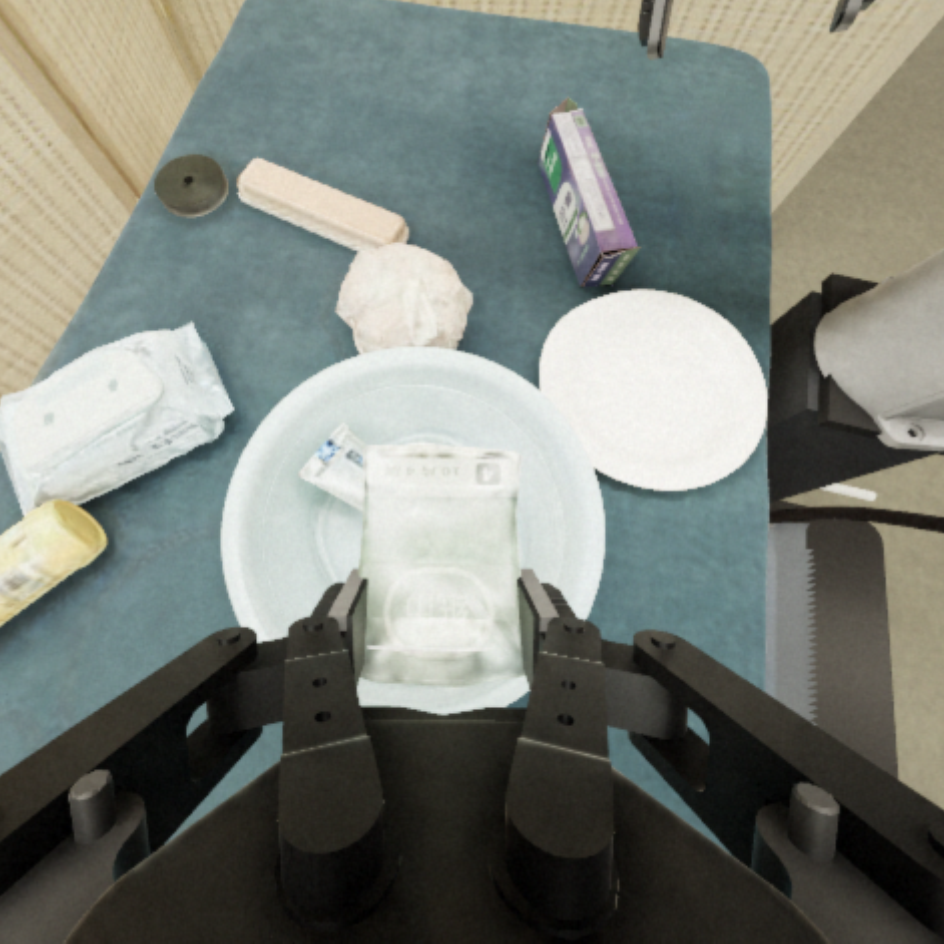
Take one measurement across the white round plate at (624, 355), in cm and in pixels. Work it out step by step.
Real size ≈ 20.5 cm
Edge pixels: (596, 298), (721, 478)
Apparent size = √((721 − 596)² + (478 − 298)²) = 219 px
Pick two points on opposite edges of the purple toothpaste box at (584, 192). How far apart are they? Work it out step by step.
Real size ≈ 6.6 cm
Edge pixels: (553, 206), (611, 181)
Apparent size = √((611 − 553)² + (206 − 181)²) = 63 px
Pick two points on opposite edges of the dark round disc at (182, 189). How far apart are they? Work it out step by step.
Real size ≈ 7.7 cm
Edge pixels: (160, 201), (222, 170)
Apparent size = √((222 − 160)² + (201 − 170)²) = 69 px
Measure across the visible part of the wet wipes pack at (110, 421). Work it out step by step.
Real size ≈ 11.0 cm
Edge pixels: (80, 356), (137, 476)
Apparent size = √((137 − 80)² + (476 − 356)²) = 133 px
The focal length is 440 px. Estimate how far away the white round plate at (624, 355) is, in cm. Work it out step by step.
Distance = focal length × real size / apparent size = 440 × 20.5 / 219 = 41.2 cm
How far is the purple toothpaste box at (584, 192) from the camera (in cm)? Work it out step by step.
Distance = focal length × real size / apparent size = 440 × 6.6 / 63 = 46.1 cm
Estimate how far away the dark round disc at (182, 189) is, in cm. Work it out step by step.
Distance = focal length × real size / apparent size = 440 × 7.7 / 69 = 49.1 cm
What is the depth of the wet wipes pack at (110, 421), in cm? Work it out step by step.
Distance = focal length × real size / apparent size = 440 × 11.0 / 133 = 36.4 cm
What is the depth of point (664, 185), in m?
0.508
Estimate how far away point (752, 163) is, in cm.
51.6
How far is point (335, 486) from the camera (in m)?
0.342
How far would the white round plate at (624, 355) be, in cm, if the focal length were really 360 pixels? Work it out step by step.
Distance = focal length × real size / apparent size = 360 × 20.5 / 219 = 33.7 cm
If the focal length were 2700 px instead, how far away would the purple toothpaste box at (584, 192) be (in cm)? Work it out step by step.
Distance = focal length × real size / apparent size = 2700 × 6.6 / 63 = 282.9 cm
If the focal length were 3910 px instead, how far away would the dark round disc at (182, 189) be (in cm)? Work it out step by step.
Distance = focal length × real size / apparent size = 3910 × 7.7 / 69 = 436.3 cm
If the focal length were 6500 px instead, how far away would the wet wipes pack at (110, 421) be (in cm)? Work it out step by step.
Distance = focal length × real size / apparent size = 6500 × 11.0 / 133 = 537.6 cm
